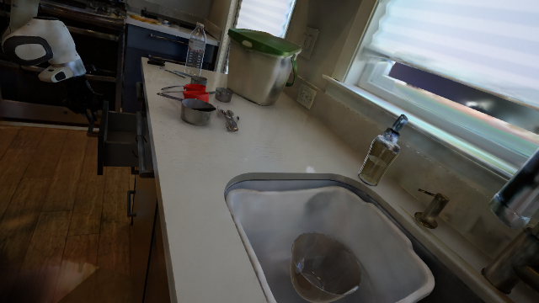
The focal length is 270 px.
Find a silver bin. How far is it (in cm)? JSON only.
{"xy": [250, 68], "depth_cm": 95.8}
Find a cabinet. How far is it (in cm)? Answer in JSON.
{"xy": [152, 292], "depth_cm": 60.6}
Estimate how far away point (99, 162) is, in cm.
90.8
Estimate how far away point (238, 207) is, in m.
0.57
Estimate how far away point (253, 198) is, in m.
0.58
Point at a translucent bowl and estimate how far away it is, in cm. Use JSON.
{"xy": [328, 264], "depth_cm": 66.5}
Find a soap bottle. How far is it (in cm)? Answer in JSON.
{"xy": [386, 150], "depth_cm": 64.0}
